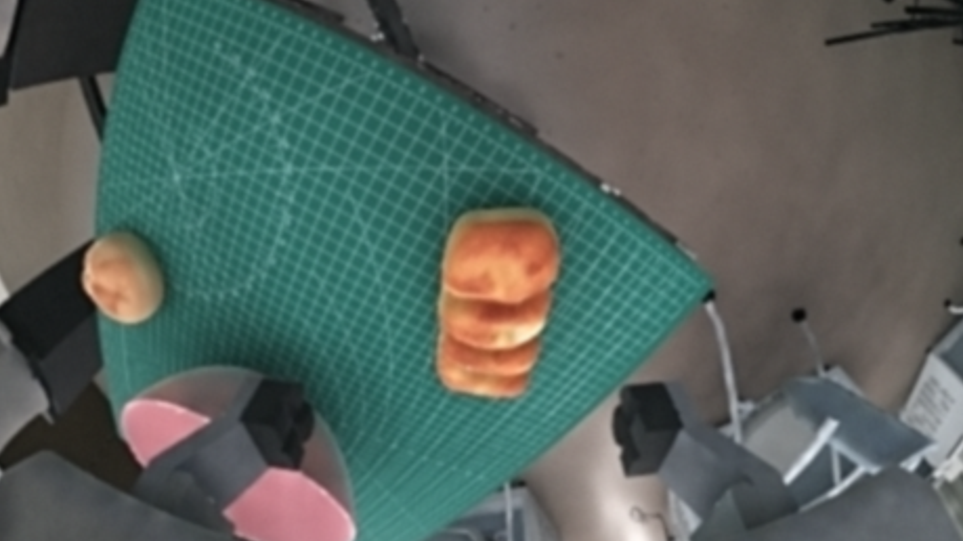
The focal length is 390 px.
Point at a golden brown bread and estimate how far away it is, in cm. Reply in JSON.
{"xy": [515, 261], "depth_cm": 18.4}
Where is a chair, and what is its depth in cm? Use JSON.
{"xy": [844, 424], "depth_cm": 57.2}
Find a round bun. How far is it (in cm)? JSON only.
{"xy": [112, 282], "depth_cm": 19.4}
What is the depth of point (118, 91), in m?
0.17
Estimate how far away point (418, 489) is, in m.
0.35
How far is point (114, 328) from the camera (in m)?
0.27
